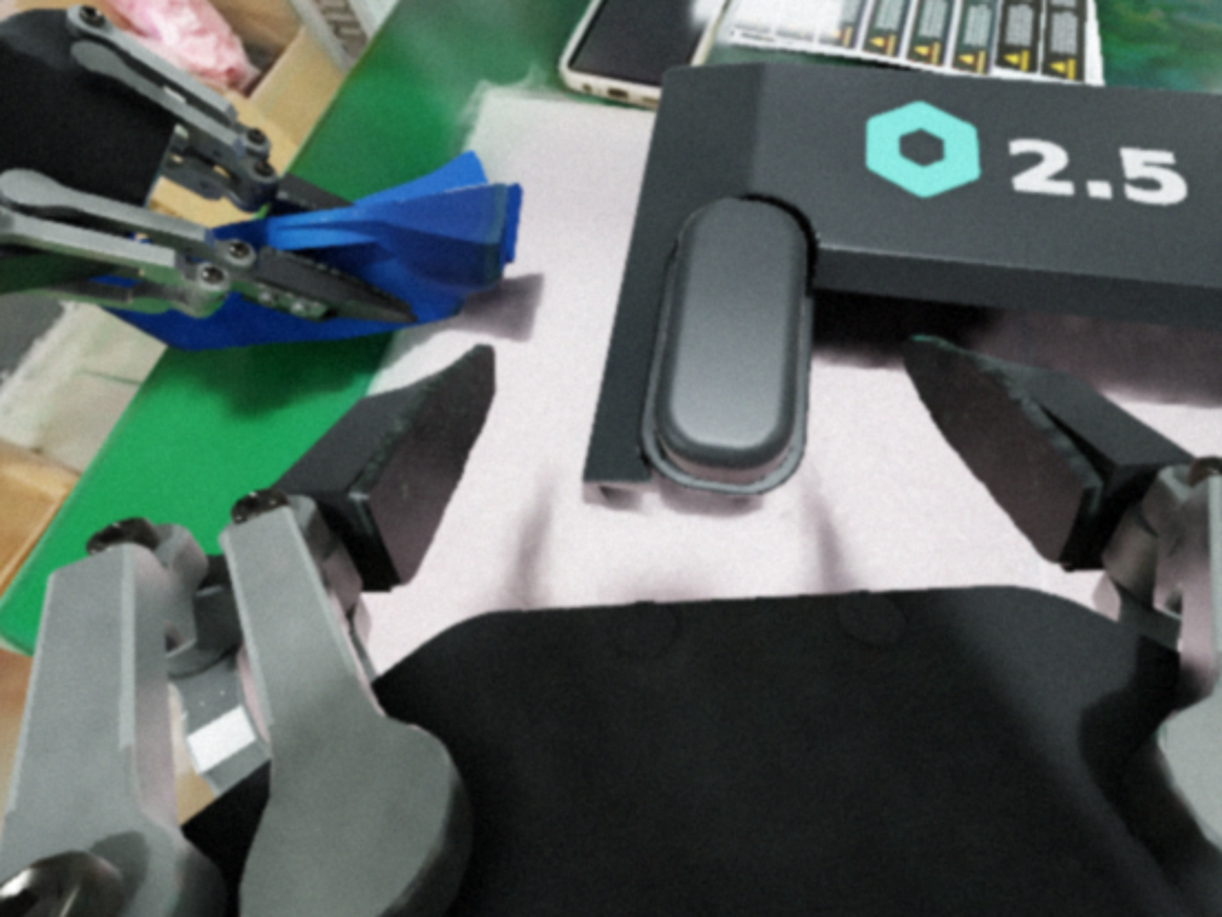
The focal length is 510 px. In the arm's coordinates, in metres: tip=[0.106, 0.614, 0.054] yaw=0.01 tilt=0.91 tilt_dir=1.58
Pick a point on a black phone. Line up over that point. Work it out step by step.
Black phone: pixel (639, 14)
Spot straight below the gripper: (693, 370)
Gap right in the picture ≈ -0.019 m
Gap up in the picture ≈ 0.290 m
Picture right, in the arm's axes = (cos(yaw), sin(yaw)) = (cos(0.01), sin(0.01)) = (1.000, 0.010)
Picture up, in the arm's axes = (-sin(yaw), cos(yaw)) = (-0.010, 1.000)
Move = gap right · picture right + gap up · picture up = -0.019 · (1.000, 0.010) + 0.290 · (-0.010, 1.000) = (-0.022, 0.290) m
Goal = tip + move = (0.106, 0.614) + (-0.022, 0.290) = (0.084, 0.904) m
Distance to move = √((-0.022)² + 0.290²) = 0.291 m
Already lined up (within 0.02 m)? 0.291 ≥ 0.02, so no
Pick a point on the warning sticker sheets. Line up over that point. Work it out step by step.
Warning sticker sheets: pixel (1026, 7)
Spot straight below the gripper: (693, 370)
Gap right in the picture ≈ 0.230 m
Gap up in the picture ≈ 0.285 m
Picture right, in the arm's axes = (cos(yaw), sin(yaw)) = (cos(0.01), sin(0.01)) = (1.000, 0.010)
Picture up, in the arm's axes = (-sin(yaw), cos(yaw)) = (-0.010, 1.000)
Move = gap right · picture right + gap up · picture up = 0.230 · (1.000, 0.010) + 0.285 · (-0.010, 1.000) = (0.227, 0.287) m
Goal = tip + move = (0.106, 0.614) + (0.227, 0.287) = (0.333, 0.901) m
Distance to move = √(0.227² + 0.287²) = 0.366 m
Already lined up (within 0.02 m)? 0.366 ≥ 0.02, so no
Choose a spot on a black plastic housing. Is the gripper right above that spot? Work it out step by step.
Black plastic housing: pixel (1061, 239)
Spot straight below the gripper: (693, 370)
Gap right in the picture ≈ 0.123 m
Gap up in the picture ≈ 0.044 m
Picture right, in the arm's axes = (cos(yaw), sin(yaw)) = (cos(0.01), sin(0.01)) = (1.000, 0.010)
Picture up, in the arm's axes = (-sin(yaw), cos(yaw)) = (-0.010, 1.000)
Move = gap right · picture right + gap up · picture up = 0.123 · (1.000, 0.010) + 0.044 · (-0.010, 1.000) = (0.123, 0.045) m
Goal = tip + move = (0.106, 0.614) + (0.123, 0.045) = (0.229, 0.659) m
Distance to move = √(0.123² + 0.045²) = 0.131 m
Lined up (within 0.02 m)? 0.131 ≥ 0.02, so no
